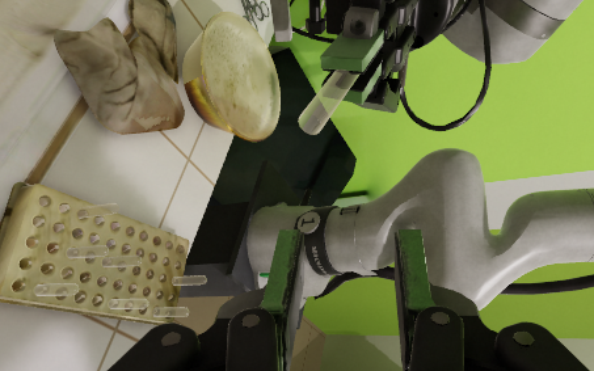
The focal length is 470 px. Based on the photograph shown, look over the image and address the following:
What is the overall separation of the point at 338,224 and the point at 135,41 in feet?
1.25

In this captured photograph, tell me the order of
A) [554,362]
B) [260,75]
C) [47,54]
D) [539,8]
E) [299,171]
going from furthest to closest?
[299,171] > [260,75] > [47,54] > [539,8] > [554,362]

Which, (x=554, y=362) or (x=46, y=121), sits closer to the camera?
(x=554, y=362)

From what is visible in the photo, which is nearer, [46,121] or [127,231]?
[46,121]

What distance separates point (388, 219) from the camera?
0.71 metres

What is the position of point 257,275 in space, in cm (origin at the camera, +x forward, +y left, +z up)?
(81.2, 6.6, -15.7)

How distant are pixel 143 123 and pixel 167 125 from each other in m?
0.05

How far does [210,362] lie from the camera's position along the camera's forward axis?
0.375 ft

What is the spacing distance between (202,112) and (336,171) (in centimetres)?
68.0

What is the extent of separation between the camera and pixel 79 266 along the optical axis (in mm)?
519

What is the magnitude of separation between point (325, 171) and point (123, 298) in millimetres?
873

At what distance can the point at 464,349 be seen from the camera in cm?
10.8

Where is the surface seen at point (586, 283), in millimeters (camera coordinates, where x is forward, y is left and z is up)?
(701, -462, -156)

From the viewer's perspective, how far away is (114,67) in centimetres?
58.9

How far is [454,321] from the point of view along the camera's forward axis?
11.1cm

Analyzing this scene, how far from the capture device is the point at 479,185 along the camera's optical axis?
0.68 m

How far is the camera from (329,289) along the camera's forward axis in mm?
895
